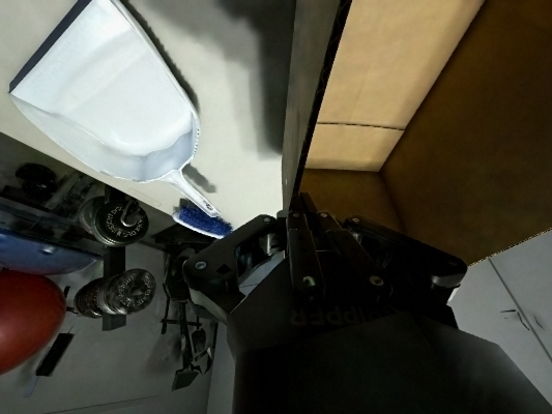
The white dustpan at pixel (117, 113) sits 32.7 centimetres from the camera.
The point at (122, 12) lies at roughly 21.4 centimetres from the camera.
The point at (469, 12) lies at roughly 21.4 centimetres from the camera.
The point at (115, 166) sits 38.1 centimetres from the camera.
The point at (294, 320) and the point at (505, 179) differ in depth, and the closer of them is the point at (294, 320).
